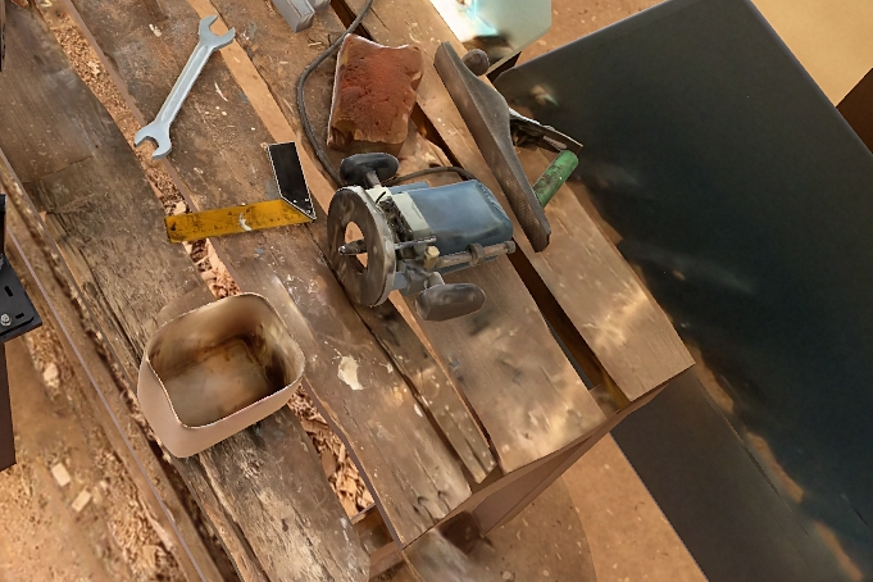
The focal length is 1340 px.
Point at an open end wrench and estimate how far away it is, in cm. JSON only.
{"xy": [181, 90], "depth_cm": 181.7}
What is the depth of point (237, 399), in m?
1.646
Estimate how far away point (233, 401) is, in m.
1.644
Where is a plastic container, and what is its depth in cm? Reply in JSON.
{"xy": [240, 340], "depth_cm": 168.0}
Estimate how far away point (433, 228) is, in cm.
168.8
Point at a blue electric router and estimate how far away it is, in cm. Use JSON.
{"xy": [442, 223], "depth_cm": 170.0}
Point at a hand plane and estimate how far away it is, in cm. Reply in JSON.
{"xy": [458, 73], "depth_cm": 187.2}
